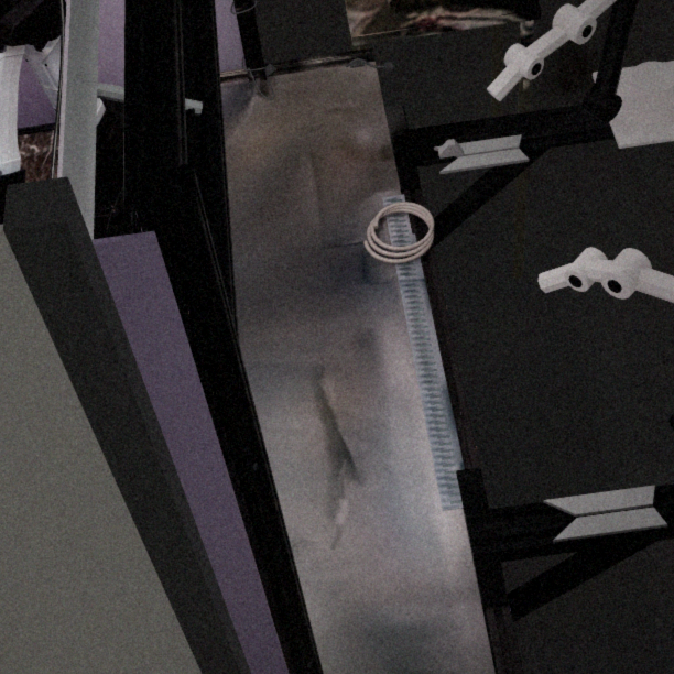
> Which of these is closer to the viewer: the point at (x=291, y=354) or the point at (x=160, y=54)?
the point at (x=160, y=54)
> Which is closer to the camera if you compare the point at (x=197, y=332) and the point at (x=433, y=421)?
the point at (x=197, y=332)
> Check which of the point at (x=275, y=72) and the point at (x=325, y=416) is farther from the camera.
the point at (x=275, y=72)
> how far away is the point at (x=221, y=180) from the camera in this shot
roughly 3.0 feet
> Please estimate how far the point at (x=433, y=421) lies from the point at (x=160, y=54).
roughly 3.3 feet
